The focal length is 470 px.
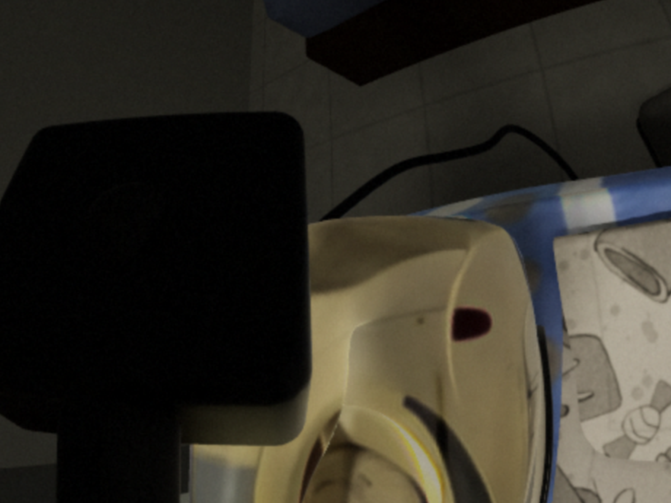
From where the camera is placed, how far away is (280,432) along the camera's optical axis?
0.162 ft

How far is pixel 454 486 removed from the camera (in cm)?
14.9

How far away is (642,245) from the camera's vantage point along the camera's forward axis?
0.16 meters

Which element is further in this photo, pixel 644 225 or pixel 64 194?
pixel 644 225

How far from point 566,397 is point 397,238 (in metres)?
0.11

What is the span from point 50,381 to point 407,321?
0.13 meters

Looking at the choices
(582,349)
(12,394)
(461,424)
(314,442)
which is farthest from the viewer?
(582,349)

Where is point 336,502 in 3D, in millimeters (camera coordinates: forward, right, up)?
(161, 2, -95)

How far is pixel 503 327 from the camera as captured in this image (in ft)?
0.52

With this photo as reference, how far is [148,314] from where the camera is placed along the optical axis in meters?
0.04

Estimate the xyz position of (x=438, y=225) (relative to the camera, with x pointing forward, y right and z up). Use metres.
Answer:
(0.161, 0.036, 0.009)

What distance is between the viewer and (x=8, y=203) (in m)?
0.05

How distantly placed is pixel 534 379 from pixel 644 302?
2.14 inches

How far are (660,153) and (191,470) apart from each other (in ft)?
3.35

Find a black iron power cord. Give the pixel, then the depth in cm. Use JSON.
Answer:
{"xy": [371, 187], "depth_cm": 24.1}

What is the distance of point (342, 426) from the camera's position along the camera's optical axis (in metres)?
0.17

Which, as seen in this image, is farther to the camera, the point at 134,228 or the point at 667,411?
the point at 667,411

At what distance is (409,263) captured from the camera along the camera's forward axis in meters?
0.15
